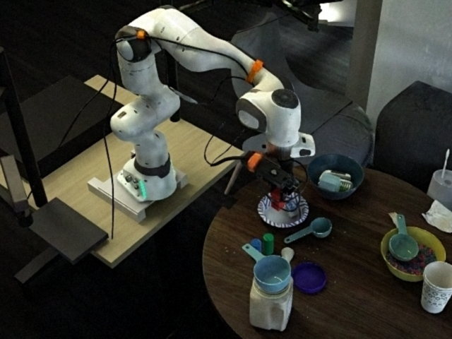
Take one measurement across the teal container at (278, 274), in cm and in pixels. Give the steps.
True size: about 8.1 cm
Edges: (257, 284), (269, 255)
Size in the image = sqrt((269 - 257)^2 + (284 - 255)^2) = 31 px
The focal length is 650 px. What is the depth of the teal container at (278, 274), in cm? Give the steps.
Depth = focal length * true size / size in the image = 650 * 8.1 / 31 = 169.8 cm
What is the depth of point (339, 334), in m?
1.668
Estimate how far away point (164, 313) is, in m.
3.001
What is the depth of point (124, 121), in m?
2.020
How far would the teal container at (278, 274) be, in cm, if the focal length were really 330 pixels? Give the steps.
Depth = focal length * true size / size in the image = 330 * 8.1 / 31 = 86.2 cm
